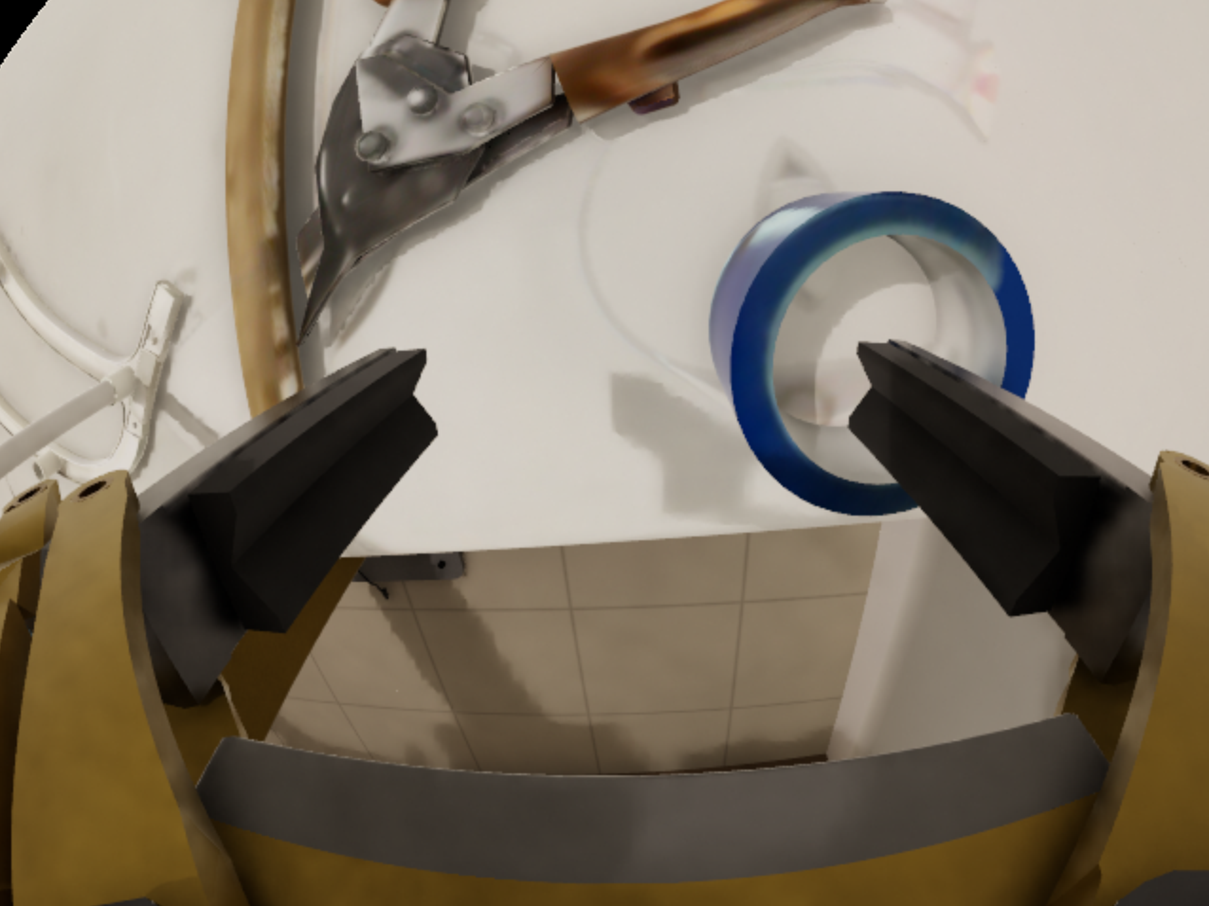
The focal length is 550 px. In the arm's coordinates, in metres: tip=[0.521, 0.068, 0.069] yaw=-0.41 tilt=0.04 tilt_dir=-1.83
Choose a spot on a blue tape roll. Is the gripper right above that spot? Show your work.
Blue tape roll: pixel (741, 334)
Spot straight below the gripper: (640, 311)
Offset right in the picture ≈ 0.028 m
Offset up in the picture ≈ 0.003 m
Picture right, in the arm's axes = (cos(yaw), sin(yaw)) = (cos(-0.41), sin(-0.41)) = (0.917, -0.399)
Picture up, in the arm's axes = (-sin(yaw), cos(yaw)) = (0.399, 0.917)
Move = offset right × picture right + offset up × picture up = 0.028 × (0.917, -0.399) + 0.003 × (0.399, 0.917) = (0.027, -0.008) m
Target = tip + move = (0.521, 0.068) + (0.027, -0.008) = (0.548, 0.060) m
Length of the move = √(0.027² + (-0.008)²) = 0.028 m
Lined up (within 0.02 m)? 0.028 ≥ 0.02, so no
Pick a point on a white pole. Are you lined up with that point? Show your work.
White pole: pixel (101, 397)
Spot straight below the gripper: (640, 311)
Offset right in the picture ≈ -0.241 m
Offset up in the picture ≈ 0.002 m
Picture right, in the arm's axes = (cos(yaw), sin(yaw)) = (cos(-0.41), sin(-0.41)) = (0.917, -0.399)
Picture up, in the arm's axes = (-sin(yaw), cos(yaw)) = (0.399, 0.917)
Move = offset right × picture right + offset up × picture up = -0.241 × (0.917, -0.399) + 0.002 × (0.399, 0.917) = (-0.220, 0.098) m
Target = tip + move = (0.521, 0.068) + (-0.220, 0.098) = (0.301, 0.166) m
Length of the move = √((-0.220)² + 0.098²) = 0.241 m
Lined up (within 0.02 m)? 0.241 ≥ 0.02, so no
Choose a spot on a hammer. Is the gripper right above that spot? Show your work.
Hammer: pixel (268, 359)
Spot straight below the gripper: (640, 311)
Offset right in the picture ≈ -0.140 m
Offset up in the picture ≈ 0.000 m
Picture right, in the arm's axes = (cos(yaw), sin(yaw)) = (cos(-0.41), sin(-0.41)) = (0.917, -0.399)
Picture up, in the arm's axes = (-sin(yaw), cos(yaw)) = (0.399, 0.917)
Move = offset right × picture right + offset up × picture up = -0.140 × (0.917, -0.399) + 0.000 × (0.399, 0.917) = (-0.128, 0.056) m
Target = tip + move = (0.521, 0.068) + (-0.128, 0.056) = (0.393, 0.124) m
Length of the move = √((-0.128)² + 0.056²) = 0.140 m
Lined up (within 0.02 m)? 0.140 ≥ 0.02, so no
